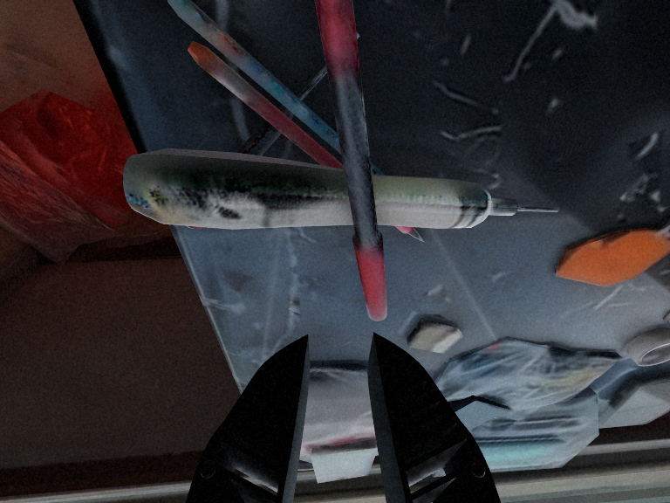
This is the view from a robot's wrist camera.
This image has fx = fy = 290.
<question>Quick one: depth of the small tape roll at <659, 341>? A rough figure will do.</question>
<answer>28 cm</answer>
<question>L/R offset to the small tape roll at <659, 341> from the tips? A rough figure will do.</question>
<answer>right by 31 cm</answer>
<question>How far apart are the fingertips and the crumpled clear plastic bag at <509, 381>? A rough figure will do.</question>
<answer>27 cm</answer>
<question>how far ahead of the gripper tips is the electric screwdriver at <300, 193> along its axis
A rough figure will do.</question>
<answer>5 cm</answer>
